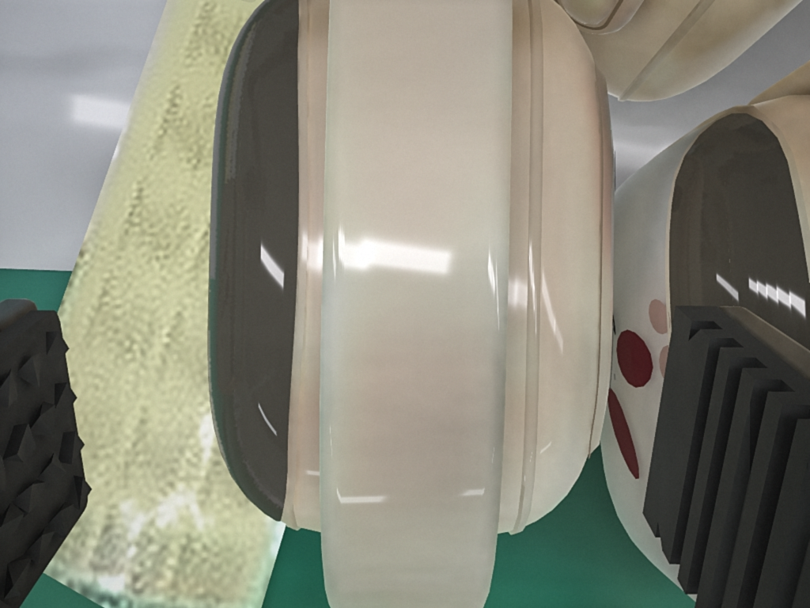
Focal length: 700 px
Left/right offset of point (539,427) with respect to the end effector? right by 25 millimetres
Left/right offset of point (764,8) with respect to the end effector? right by 73 millimetres
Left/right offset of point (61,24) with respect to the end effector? left by 94 millimetres
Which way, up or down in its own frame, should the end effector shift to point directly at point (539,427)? down
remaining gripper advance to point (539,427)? 37 millimetres
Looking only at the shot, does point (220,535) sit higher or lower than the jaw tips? lower
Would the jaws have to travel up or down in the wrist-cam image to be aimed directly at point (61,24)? up
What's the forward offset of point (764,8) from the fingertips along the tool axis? 82 millimetres
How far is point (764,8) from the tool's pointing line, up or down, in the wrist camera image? up by 42 millimetres
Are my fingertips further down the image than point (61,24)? yes
